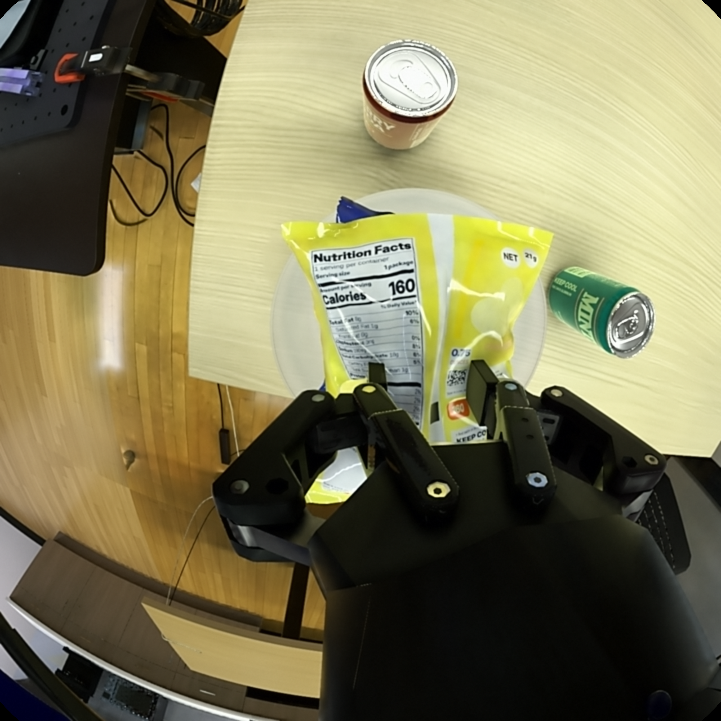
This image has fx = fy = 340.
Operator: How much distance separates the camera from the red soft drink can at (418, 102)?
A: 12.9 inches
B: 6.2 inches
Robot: B
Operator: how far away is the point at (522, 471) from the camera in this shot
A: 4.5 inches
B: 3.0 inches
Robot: B
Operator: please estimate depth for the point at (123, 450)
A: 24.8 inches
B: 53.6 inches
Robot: B
